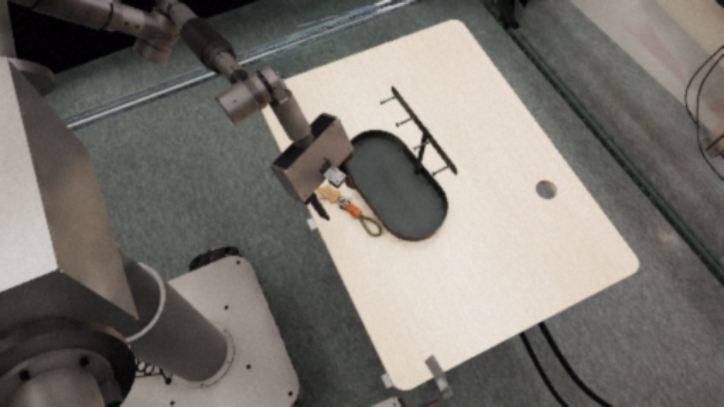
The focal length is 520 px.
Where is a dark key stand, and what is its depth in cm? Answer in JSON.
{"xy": [416, 194], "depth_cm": 119.2}
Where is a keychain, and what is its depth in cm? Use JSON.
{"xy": [348, 208], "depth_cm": 116.2}
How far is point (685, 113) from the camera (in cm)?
222.0
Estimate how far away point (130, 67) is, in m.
2.27
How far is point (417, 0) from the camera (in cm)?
243.7
